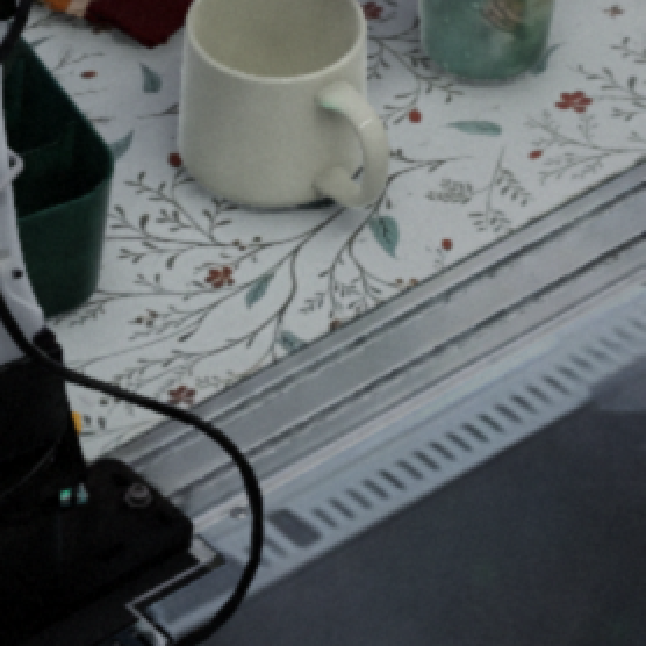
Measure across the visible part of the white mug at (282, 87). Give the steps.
Real size ≈ 9.7 cm
Edge pixels: (181, 85), (366, 89)
Apparent size = √((366 - 181)² + (89 - 85)²) = 185 px
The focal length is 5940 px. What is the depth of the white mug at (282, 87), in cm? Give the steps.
Depth = focal length · real size / apparent size = 5940 · 9.7 / 185 = 311.4 cm
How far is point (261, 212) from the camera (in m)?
3.121
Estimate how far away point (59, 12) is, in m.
3.250
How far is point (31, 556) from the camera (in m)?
2.857
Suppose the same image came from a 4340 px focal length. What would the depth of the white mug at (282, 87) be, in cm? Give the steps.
Depth = focal length · real size / apparent size = 4340 · 9.7 / 185 = 227.6 cm
